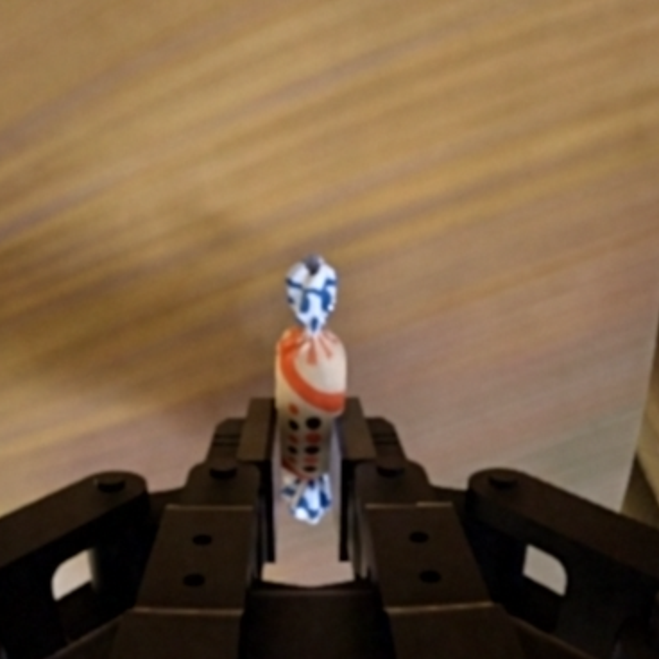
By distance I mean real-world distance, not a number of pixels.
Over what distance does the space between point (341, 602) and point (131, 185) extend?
102 millimetres

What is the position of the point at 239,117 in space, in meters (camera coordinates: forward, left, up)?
(0.138, 0.019, 0.044)

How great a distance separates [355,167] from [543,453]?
0.385 feet

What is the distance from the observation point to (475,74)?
0.135m

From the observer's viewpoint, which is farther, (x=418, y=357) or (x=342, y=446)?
(x=418, y=357)

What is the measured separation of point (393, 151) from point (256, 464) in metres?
0.072

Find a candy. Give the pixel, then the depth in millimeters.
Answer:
[310,344], 135 millimeters

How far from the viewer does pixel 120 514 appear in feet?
0.331

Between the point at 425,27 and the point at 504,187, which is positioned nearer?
the point at 425,27

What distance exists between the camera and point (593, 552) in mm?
88

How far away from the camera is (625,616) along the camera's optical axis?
0.276ft

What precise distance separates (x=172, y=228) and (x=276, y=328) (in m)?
0.037

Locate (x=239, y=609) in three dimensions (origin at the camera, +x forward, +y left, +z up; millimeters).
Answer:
(69, 10, -30)

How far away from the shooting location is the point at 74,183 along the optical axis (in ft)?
0.471

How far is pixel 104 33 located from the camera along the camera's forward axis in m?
0.124

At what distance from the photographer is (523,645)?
0.071 meters

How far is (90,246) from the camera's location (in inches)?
6.05
